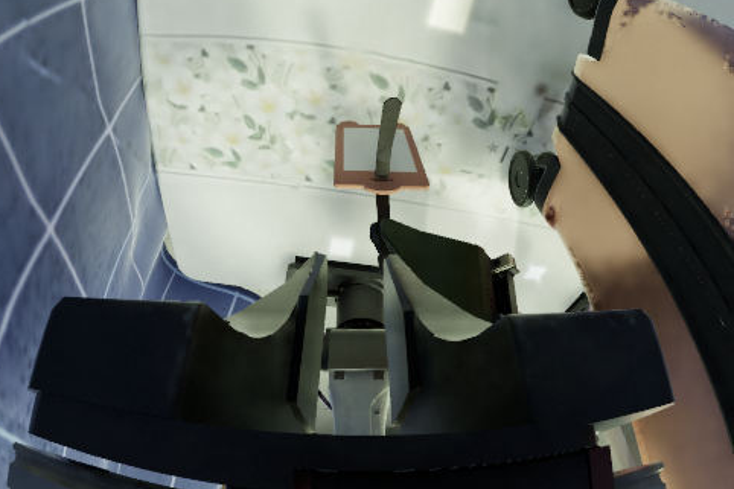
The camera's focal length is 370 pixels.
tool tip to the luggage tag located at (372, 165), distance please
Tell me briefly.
I estimate 0.137 m.
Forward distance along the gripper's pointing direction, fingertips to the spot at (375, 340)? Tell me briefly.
0.064 m along the approach axis.
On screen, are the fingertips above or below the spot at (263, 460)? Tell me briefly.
In the shot, the fingertips are above the spot at (263, 460).
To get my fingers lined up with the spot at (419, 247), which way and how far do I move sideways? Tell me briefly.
Approximately 0.043 m to the right.
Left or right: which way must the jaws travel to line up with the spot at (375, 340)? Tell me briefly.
The spot at (375, 340)? right.
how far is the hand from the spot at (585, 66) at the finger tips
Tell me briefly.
Approximately 0.224 m.
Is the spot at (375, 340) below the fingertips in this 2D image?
Yes.
